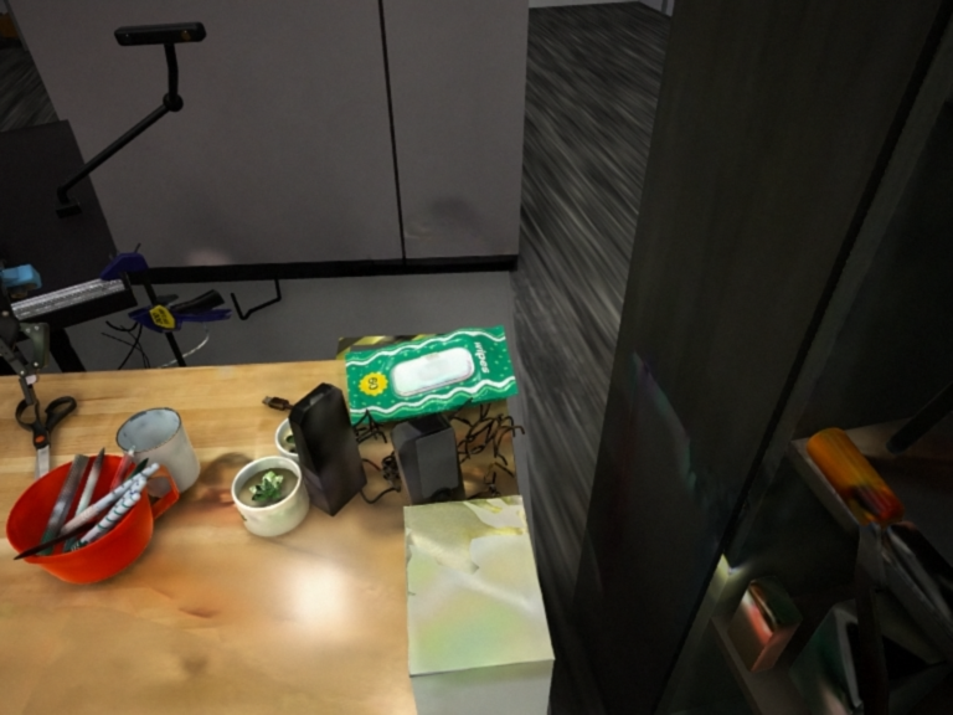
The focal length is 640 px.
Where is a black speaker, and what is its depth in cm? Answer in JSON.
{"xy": [335, 471], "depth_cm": 75.7}
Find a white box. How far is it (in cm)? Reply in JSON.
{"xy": [477, 569], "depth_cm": 55.2}
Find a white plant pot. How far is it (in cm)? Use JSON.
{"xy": [276, 481], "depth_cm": 77.0}
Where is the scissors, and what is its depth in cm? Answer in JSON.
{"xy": [41, 468], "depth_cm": 83.9}
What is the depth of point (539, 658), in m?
0.49
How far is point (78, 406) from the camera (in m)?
0.94
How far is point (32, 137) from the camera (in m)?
1.89
